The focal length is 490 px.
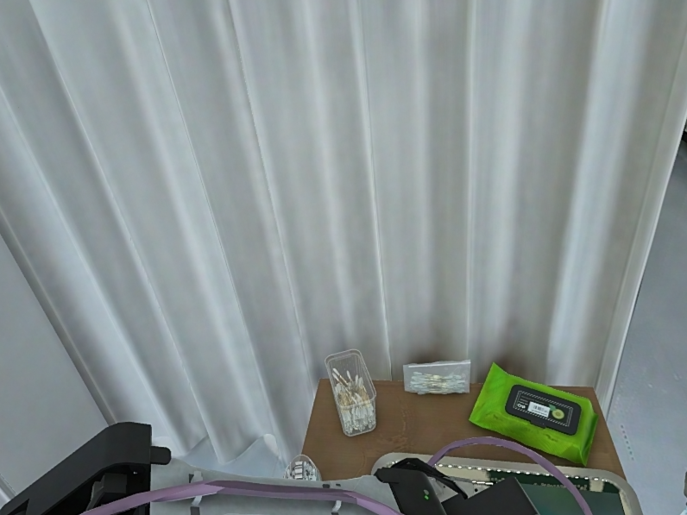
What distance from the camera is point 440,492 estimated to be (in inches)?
21.36

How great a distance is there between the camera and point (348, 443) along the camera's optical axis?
798 mm

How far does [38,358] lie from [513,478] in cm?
93.5

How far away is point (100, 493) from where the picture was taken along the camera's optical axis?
0.900 feet

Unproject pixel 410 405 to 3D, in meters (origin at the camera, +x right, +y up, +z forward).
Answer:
(0.114, -0.250, 0.844)

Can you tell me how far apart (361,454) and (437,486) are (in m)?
0.26

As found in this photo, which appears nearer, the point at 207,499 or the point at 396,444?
the point at 207,499

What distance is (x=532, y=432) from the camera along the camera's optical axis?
2.432 ft

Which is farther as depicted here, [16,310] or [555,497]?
[16,310]

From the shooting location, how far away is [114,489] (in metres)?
0.28

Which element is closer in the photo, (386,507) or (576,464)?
(386,507)

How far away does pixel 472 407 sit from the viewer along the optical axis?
0.83 metres

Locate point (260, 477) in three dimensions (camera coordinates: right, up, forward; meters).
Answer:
(-0.054, -0.144, 0.331)

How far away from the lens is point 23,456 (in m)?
0.96

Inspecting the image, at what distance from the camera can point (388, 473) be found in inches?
15.34

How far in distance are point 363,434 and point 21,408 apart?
0.65 metres
